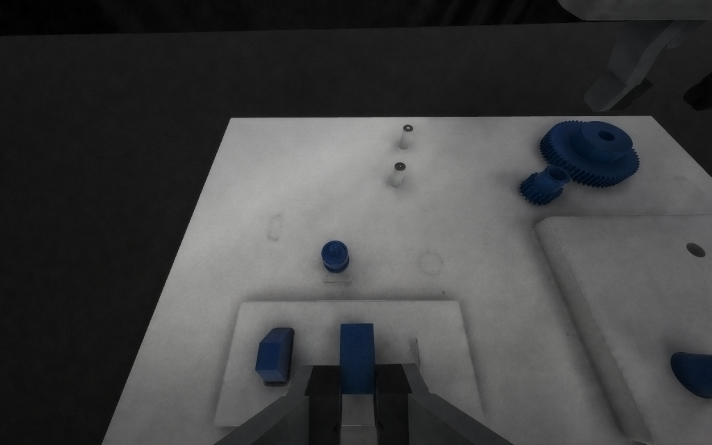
Comparing how far the small blue block at <278, 365> and the small blue gear at <533, 185> are from the camera, the farther is the small blue gear.
Looking at the big blue round gear at <601, 160> and the small blue stepped cylinder at <339, 258>, the camera sits closer to the small blue stepped cylinder.
The camera is separated from point <699, 440> by 3 in.
Measured point to point, the small blue block at <278, 365> and the small blue gear at <533, 185> are 7 in apart.
From the look of it, point <362, 218> is 6 in from the camera.
In the real scene, the big blue round gear at <601, 160> and the small blue stepped cylinder at <339, 258> are separated by 8 in, point to point.
